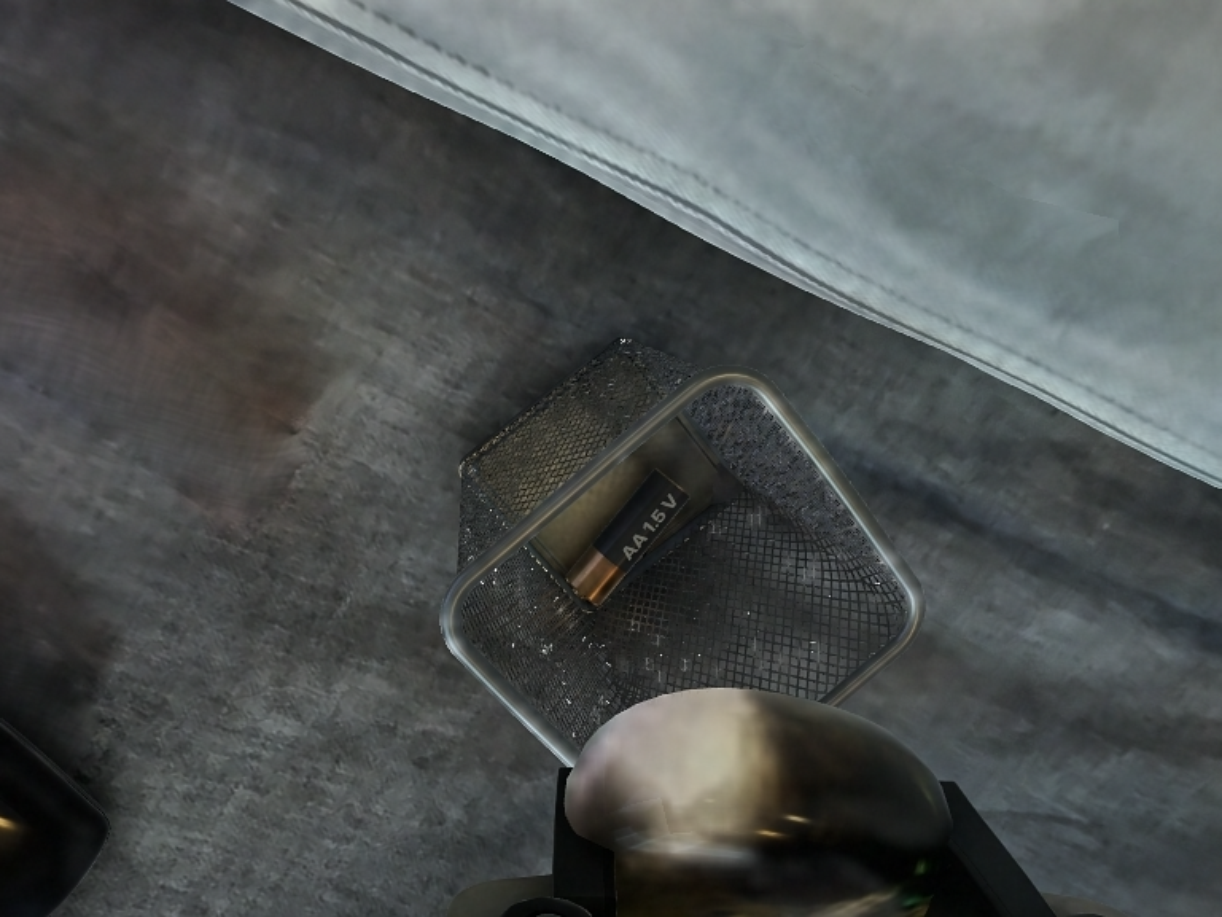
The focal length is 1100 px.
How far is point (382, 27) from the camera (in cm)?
19.9
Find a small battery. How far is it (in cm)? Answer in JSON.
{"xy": [627, 542], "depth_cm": 35.4}
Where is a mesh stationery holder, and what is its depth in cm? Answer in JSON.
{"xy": [599, 470], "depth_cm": 25.0}
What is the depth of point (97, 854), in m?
0.337
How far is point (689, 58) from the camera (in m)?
0.179
